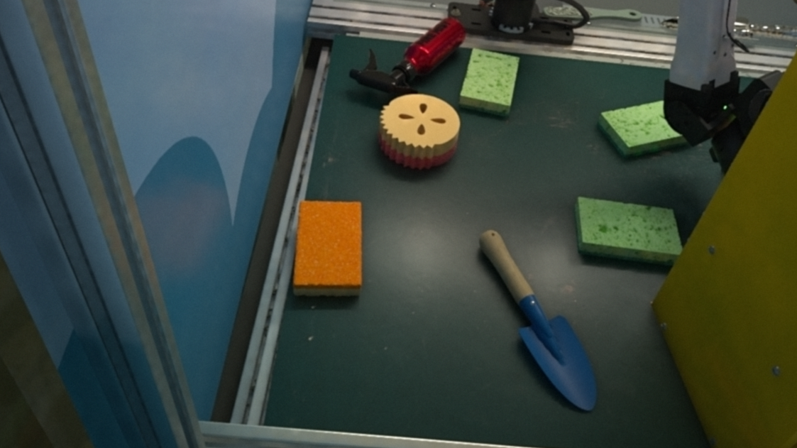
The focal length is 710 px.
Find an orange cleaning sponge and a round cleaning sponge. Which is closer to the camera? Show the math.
Orange cleaning sponge: pixel (326, 251), depth ~ 74.5 cm
Round cleaning sponge: pixel (419, 126), depth ~ 88.0 cm
Comparison: 74.5 < 88.0
Closer: orange cleaning sponge
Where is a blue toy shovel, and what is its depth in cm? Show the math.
Position in the image: (555, 351)
Edges: (484, 232), (593, 407)
Apparent span = sqrt((593 - 484)**2 + (407 - 232)**2) = 206 px
True span ~ 20.8 cm
Distance from the camera = focal length * true span / apparent span = 710 * 20.8 / 206 = 71.7 cm
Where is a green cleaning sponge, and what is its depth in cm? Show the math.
Position in the image: (592, 219)
Edges: (575, 224), (679, 238)
Apparent span = sqrt((679 - 575)**2 + (238 - 224)**2) = 105 px
True span ~ 11.8 cm
Distance from the camera = focal length * true span / apparent span = 710 * 11.8 / 105 = 79.8 cm
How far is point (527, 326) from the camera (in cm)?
72.7
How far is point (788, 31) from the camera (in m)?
1.161
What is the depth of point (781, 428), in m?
0.554
